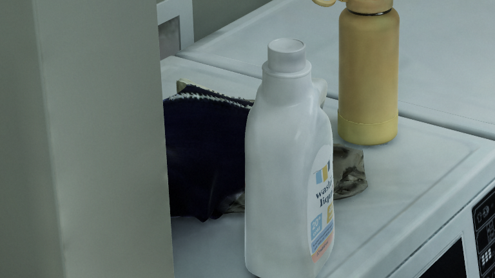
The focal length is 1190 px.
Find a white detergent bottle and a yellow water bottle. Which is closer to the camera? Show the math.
White detergent bottle: pixel (279, 204), depth ≈ 142.7 cm
Yellow water bottle: pixel (380, 38), depth ≈ 174.2 cm
Depths: 142.7 < 174.2
Closer: white detergent bottle
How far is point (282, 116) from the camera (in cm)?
141.9
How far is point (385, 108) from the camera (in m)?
1.798
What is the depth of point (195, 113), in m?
1.632
